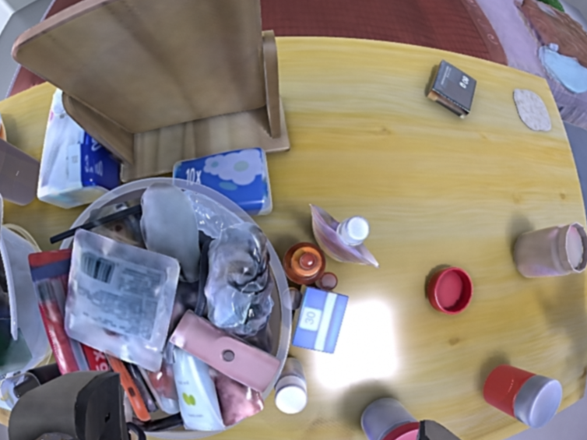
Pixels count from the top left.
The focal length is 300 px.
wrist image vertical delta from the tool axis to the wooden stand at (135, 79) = Up by 8.1 inches.
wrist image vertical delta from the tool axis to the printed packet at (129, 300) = Up by 1.1 inches.
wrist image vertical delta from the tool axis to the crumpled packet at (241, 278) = Up by 1.9 inches.
